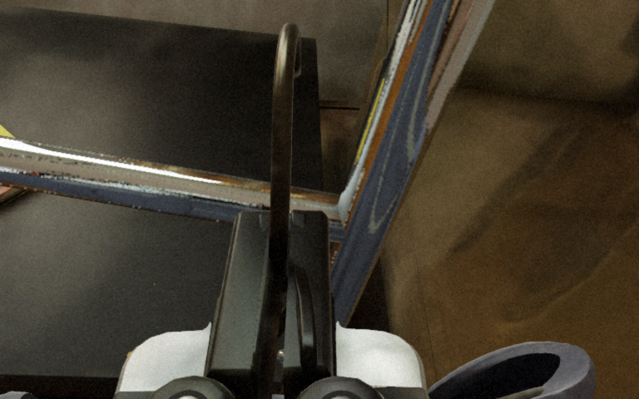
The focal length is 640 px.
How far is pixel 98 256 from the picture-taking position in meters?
0.701

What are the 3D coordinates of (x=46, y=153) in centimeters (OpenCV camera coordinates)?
(-10.9, -1.8, 25.5)

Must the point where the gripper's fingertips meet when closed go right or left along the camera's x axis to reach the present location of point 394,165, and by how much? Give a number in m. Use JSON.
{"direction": "right", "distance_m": 0.033}

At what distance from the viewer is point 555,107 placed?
100.1 centimetres

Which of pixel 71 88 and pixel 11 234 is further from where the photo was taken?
pixel 71 88

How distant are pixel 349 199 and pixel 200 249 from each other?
50.1 centimetres

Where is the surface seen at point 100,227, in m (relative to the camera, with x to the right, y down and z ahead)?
(-0.248, 0.032, 0.724)

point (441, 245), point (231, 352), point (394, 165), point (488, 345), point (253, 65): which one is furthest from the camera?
point (253, 65)

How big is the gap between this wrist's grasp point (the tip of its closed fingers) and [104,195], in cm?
16.1

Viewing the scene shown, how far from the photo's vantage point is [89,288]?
2.218 feet

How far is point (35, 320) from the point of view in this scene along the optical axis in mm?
645

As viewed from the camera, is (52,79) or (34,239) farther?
(52,79)

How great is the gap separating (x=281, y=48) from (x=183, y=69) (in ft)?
2.768

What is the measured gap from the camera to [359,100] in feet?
5.220

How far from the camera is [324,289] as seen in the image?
0.311 ft

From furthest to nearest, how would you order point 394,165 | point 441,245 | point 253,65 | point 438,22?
1. point 253,65
2. point 441,245
3. point 394,165
4. point 438,22

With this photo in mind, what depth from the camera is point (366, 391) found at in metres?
0.076

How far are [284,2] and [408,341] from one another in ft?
2.776

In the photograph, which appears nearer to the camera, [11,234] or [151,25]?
[11,234]

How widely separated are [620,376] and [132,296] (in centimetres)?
53.3

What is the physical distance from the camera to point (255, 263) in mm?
100

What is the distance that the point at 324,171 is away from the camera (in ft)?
4.699

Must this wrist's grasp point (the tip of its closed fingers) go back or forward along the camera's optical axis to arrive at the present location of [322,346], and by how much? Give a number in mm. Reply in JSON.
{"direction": "back", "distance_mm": 33}

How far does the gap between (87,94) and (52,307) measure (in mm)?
315

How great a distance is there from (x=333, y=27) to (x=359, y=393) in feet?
4.541

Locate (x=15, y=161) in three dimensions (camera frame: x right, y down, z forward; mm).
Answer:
(-120, -15, 252)

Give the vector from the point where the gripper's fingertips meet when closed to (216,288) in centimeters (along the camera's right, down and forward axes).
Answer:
(-10.6, 8.8, 58.2)
